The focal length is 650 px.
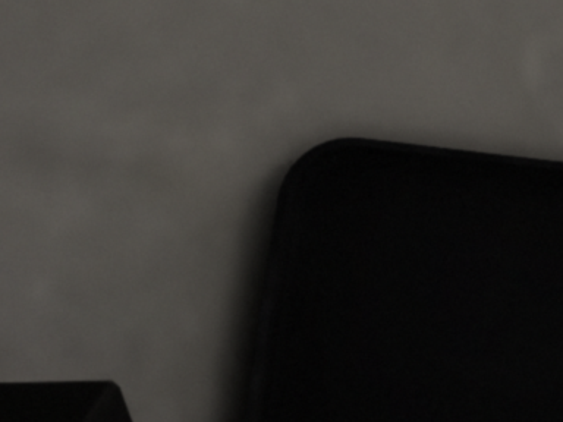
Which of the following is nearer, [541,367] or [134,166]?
[541,367]

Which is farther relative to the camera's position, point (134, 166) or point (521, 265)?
point (134, 166)

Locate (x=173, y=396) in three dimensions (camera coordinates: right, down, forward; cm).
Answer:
(-3.8, 6.7, 25.6)

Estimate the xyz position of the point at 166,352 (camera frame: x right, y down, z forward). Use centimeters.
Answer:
(-4.1, 5.2, 25.9)

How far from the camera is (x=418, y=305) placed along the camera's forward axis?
25.3 centimetres

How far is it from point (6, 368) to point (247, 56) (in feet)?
0.49

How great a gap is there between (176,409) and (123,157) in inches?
3.96

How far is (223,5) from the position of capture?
293mm

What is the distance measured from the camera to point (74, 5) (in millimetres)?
298

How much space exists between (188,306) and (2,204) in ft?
0.28

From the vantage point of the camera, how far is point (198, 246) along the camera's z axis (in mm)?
269

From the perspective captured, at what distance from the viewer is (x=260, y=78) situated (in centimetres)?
28.4

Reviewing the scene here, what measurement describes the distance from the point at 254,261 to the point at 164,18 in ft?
0.38

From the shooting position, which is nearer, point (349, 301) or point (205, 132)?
point (349, 301)

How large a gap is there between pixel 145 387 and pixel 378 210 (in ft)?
0.36

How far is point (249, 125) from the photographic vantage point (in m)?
0.28

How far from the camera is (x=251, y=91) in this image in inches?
11.12

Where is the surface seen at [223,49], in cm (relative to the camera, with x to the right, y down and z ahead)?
(-2.5, -7.2, 28.8)

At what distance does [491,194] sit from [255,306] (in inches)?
4.15

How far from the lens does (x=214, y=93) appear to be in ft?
0.93

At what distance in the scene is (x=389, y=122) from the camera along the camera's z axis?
275 millimetres
